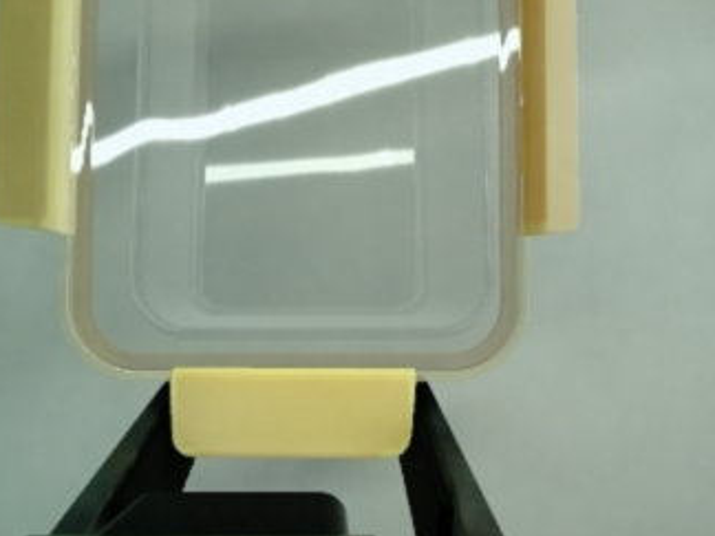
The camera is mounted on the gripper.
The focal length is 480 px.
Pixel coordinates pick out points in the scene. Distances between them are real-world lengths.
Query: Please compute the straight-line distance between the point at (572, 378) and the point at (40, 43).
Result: ~259 millimetres.
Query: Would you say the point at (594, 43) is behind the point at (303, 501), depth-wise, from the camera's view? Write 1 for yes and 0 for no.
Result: 1
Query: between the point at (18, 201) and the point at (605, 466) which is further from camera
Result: The point at (605, 466).
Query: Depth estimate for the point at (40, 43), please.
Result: ~131 millimetres.
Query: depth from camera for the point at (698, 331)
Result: ~259 millimetres.
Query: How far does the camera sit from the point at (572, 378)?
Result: ~247 millimetres.
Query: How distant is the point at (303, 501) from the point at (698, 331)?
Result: ~279 millimetres.
